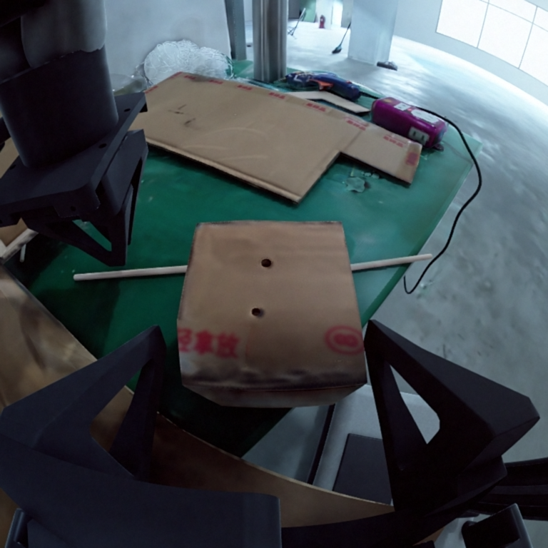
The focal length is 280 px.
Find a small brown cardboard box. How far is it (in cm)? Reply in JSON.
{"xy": [235, 337], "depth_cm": 10.1}
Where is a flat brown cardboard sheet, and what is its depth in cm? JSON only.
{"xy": [183, 111], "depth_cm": 32.8}
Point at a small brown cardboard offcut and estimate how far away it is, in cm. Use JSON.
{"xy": [329, 98], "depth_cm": 38.7}
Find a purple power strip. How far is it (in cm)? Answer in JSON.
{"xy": [402, 115], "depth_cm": 31.0}
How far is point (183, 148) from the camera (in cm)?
28.5
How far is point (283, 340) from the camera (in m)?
0.101
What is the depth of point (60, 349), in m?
0.135
